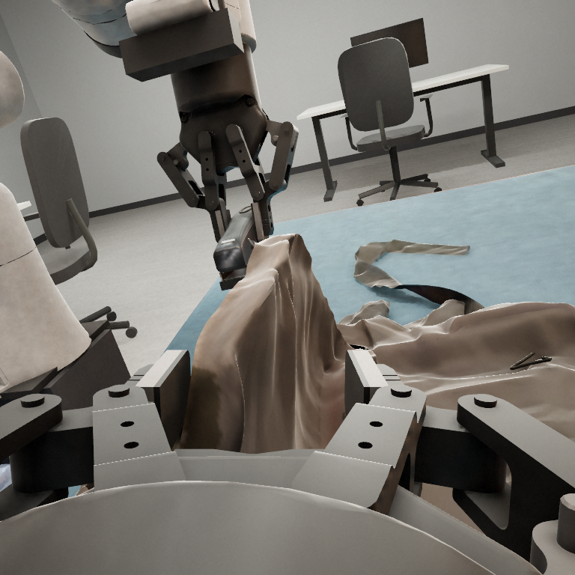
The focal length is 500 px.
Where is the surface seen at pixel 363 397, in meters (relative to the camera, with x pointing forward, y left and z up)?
(0.130, -0.020, -0.028)

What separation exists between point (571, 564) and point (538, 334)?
0.36 m

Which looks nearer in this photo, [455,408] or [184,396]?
[184,396]

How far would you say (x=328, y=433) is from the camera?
33.1 centimetres

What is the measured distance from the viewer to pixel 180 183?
0.46 meters

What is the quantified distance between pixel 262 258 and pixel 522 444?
151mm

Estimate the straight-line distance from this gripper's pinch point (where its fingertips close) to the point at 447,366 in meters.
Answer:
0.28

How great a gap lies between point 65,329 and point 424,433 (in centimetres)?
59.9

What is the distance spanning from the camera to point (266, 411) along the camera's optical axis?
193 mm

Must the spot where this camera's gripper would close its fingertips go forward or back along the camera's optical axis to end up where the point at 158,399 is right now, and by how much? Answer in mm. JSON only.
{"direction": "back", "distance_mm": 34}

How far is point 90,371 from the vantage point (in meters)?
0.65

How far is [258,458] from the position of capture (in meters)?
0.09

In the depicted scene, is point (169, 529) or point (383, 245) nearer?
point (169, 529)

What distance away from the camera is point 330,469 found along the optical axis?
72 millimetres

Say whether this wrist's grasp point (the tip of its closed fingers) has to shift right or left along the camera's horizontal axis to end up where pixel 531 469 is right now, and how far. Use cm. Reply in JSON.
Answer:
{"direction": "right", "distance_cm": 5.1}

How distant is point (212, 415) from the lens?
0.492ft

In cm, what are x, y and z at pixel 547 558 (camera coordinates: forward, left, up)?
(7.6, -3.9, -4.1)

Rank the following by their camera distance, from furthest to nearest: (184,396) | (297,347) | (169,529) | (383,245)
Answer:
(383,245), (297,347), (184,396), (169,529)

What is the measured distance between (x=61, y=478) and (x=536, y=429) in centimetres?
10.5

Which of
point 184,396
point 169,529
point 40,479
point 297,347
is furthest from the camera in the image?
point 297,347

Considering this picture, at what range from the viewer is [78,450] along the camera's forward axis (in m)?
0.12

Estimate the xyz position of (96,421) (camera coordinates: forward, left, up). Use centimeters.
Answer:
(9.4, 3.6, -2.5)

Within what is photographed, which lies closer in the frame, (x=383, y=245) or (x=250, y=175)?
(x=250, y=175)

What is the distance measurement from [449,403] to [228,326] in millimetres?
244

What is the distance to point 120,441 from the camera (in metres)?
0.09

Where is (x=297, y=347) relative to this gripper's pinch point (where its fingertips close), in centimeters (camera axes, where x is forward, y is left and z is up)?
(15.1, -1.3, -0.7)
